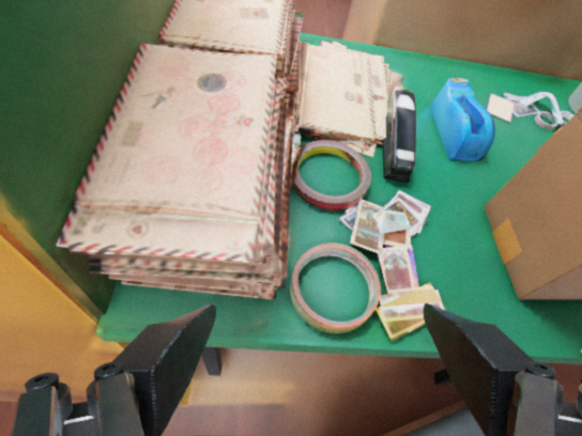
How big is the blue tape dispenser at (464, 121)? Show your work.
Actual span ≈ 12.1 cm
Endpoints: (449, 79), (479, 161)
Apparent span = √((479 − 449)² + (161 − 79)²) = 87 px
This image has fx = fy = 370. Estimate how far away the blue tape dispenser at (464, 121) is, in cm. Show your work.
Depth = focal length × actual span / apparent span = 370 × 12.1 / 87 = 51.5 cm
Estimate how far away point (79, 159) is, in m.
0.247
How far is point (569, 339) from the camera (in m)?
0.381
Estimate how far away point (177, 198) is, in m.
0.249
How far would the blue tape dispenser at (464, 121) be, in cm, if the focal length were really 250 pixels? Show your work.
Depth = focal length × actual span / apparent span = 250 × 12.1 / 87 = 34.8 cm
